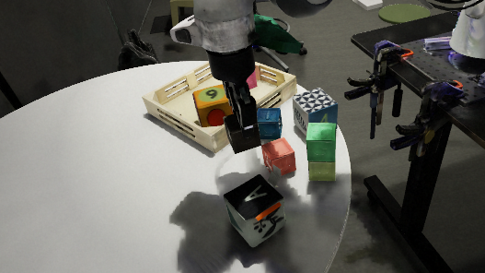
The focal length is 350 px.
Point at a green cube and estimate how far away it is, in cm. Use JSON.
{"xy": [321, 144], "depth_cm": 64.8}
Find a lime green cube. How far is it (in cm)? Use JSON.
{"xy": [323, 173], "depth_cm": 69.6}
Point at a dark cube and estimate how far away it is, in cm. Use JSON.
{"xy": [235, 140], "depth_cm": 64.1}
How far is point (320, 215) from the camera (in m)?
0.640
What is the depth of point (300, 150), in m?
0.780
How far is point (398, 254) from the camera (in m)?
1.370
